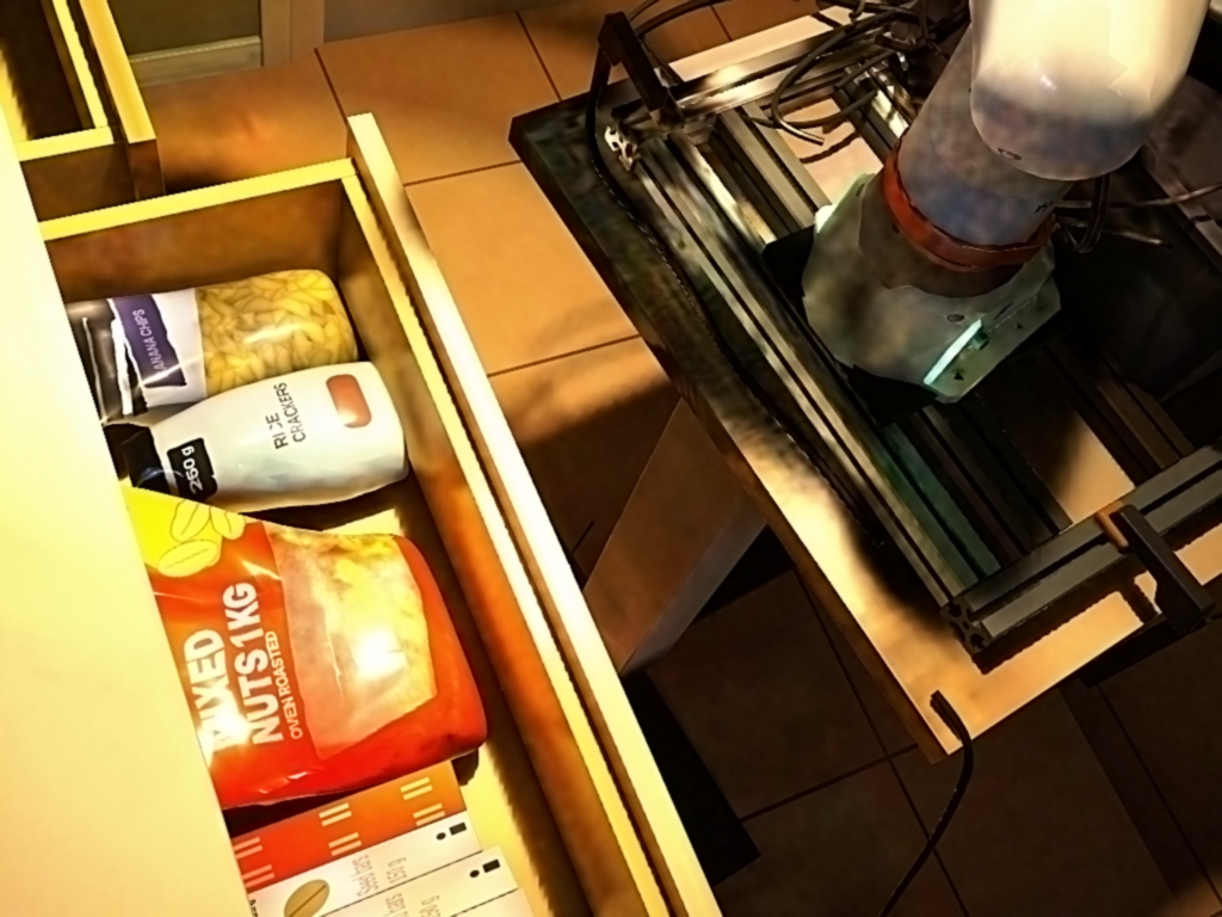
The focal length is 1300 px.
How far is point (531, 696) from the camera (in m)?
0.86
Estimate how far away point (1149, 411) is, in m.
1.05
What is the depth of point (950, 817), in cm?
99.1
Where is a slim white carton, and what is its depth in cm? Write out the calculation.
Location: (451, 842)
Edge pixels: (357, 852), (373, 895)
Span in pixels = √((373 - 357)² + (895 - 852)²) = 46 px
Real span ≈ 2.7 cm
Depth = focal length · real span / span in pixels = 1300 · 2.7 / 46 = 76.3 cm
